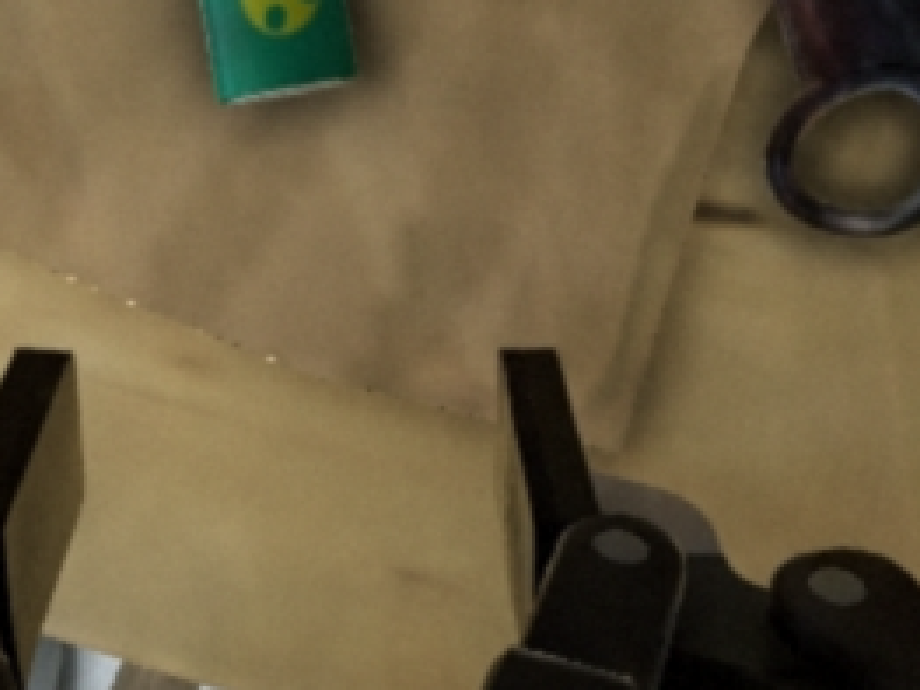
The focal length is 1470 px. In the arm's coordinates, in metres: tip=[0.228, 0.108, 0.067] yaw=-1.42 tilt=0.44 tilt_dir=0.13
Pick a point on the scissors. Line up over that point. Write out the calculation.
Scissors: at (848, 5)
Spot straight below the gripper: (302, 356)
Offset right in the image: about 0.095 m
Offset up in the image: about 0.062 m
Image right, in the arm's axes = (cos(yaw), sin(yaw)) = (cos(-1.42), sin(-1.42)) = (0.150, -0.989)
Image up, in the arm's axes = (-sin(yaw), cos(yaw)) = (0.989, 0.150)
Move = offset right * image right + offset up * image up = 0.095 * (0.150, -0.989) + 0.062 * (0.989, 0.150) = (0.076, -0.085) m
Target = tip + move = (0.228, 0.108) + (0.076, -0.085) = (0.304, 0.023) m
Length of the move = sqrt(0.076^2 + (-0.085)^2) = 0.114 m
Lined up to begin with (within 0.02 m)? 0.114 >= 0.02, so no
